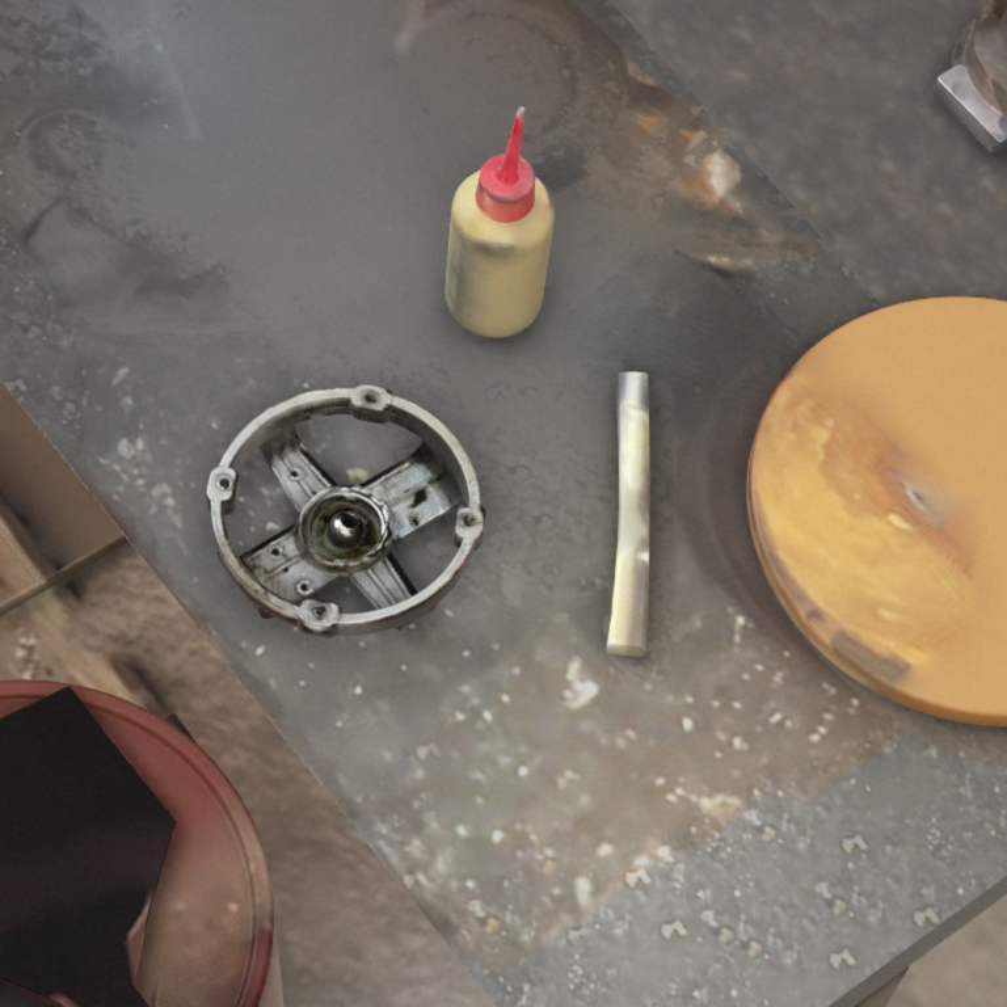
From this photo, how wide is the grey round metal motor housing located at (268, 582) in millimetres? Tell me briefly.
Close to 107 mm.

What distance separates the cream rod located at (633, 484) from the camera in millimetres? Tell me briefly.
1156 mm from the camera.

